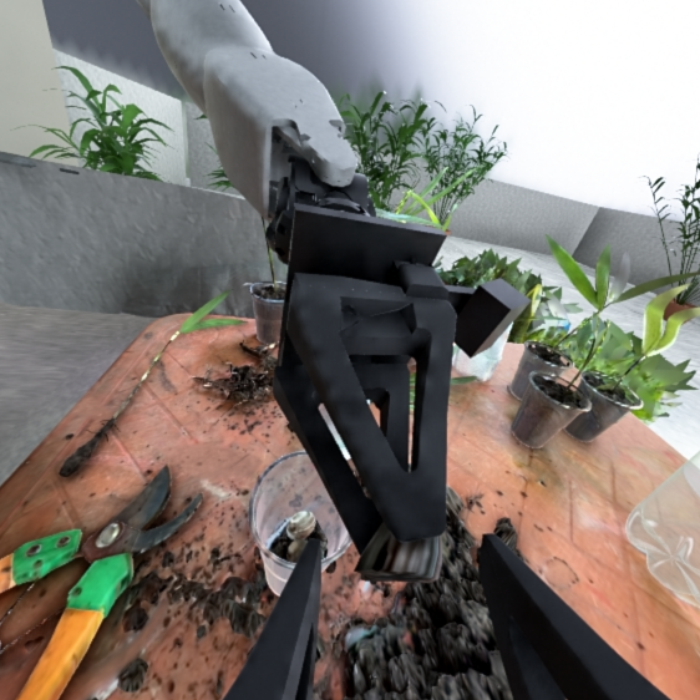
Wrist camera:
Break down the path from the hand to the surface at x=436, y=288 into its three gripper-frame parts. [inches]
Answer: Right 0.8 inches / up 2.6 inches / forward 2.1 inches.
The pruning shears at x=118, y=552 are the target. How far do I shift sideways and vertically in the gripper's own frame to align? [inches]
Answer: Left 7.2 inches / down 5.2 inches.
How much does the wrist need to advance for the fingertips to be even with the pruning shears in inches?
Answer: Approx. 3.8 inches.
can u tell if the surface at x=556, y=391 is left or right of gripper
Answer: Right.
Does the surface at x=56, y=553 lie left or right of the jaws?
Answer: Left.
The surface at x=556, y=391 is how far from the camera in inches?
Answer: Approx. 14.4 inches.
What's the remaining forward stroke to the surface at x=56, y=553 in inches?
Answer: Approx. 3.5 inches.
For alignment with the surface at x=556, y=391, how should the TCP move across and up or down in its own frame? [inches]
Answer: Right 9.7 inches / down 3.9 inches.
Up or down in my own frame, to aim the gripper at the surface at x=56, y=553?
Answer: Down.
